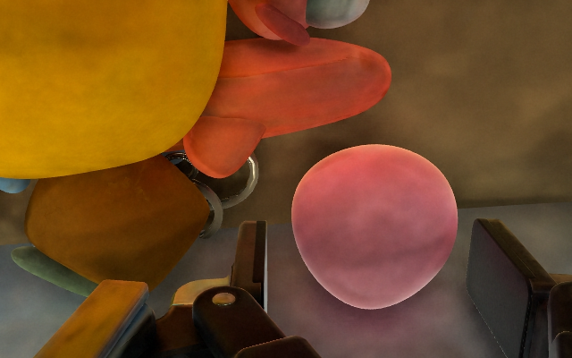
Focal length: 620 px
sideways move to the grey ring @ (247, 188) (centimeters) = left: 3.3
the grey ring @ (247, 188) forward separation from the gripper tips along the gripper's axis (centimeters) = 1.8
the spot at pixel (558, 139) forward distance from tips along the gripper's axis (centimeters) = 2.4
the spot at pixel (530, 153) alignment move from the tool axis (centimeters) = right: 5.4, up: 1.6
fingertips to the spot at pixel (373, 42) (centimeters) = 5.3
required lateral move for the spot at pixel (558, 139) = right
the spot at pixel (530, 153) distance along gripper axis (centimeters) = 2.5
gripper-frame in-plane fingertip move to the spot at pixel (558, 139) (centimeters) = right: 6.1, up: 2.1
